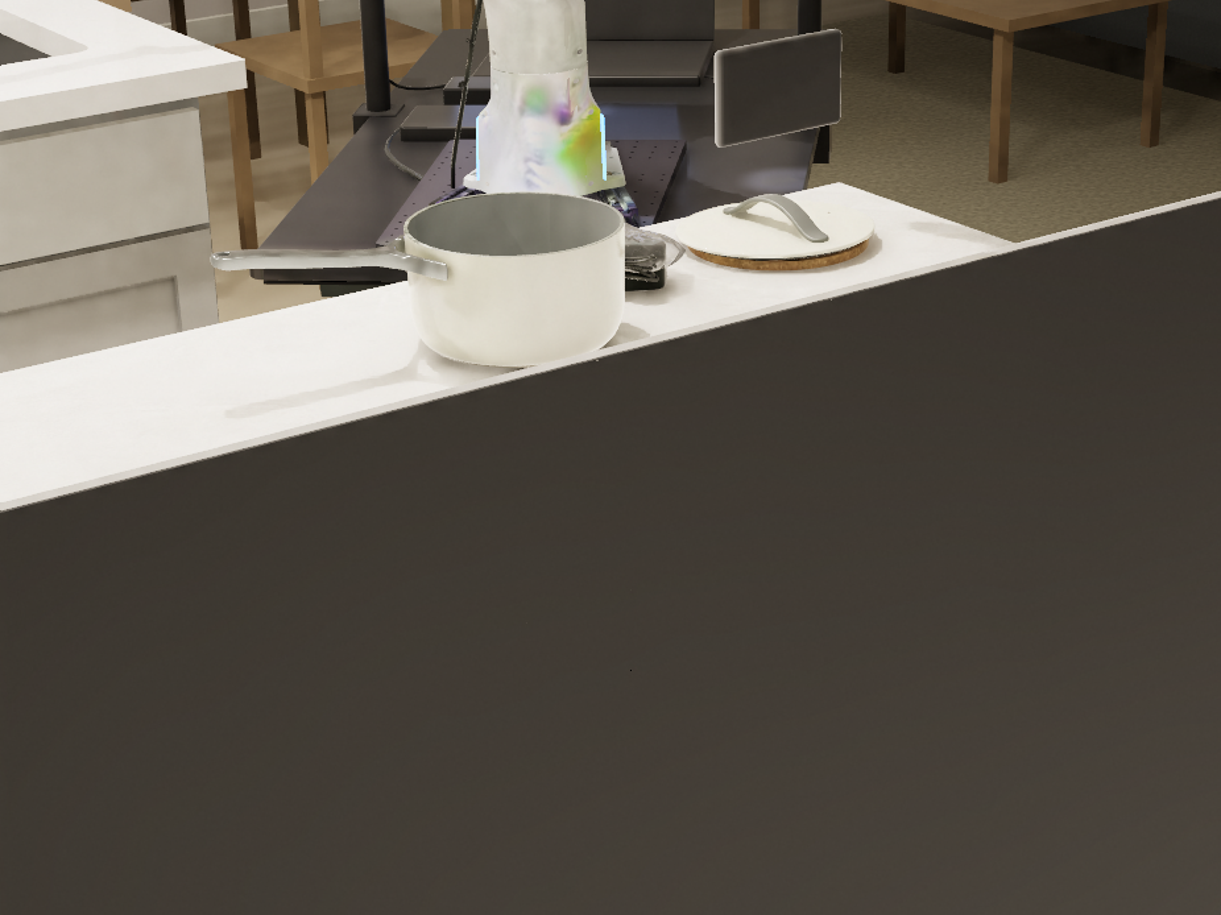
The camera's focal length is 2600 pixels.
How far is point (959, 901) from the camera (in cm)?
235.6
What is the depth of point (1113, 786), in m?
2.432
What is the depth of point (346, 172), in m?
3.221
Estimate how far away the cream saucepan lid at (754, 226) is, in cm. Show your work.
True span: about 20.2 cm
Edges: (676, 226), (875, 226)
Span in pixels = 875 - 676 = 199 px
Distance = focal length * true span / span in pixels = 2600 * 20.2 / 199 = 263.9 cm
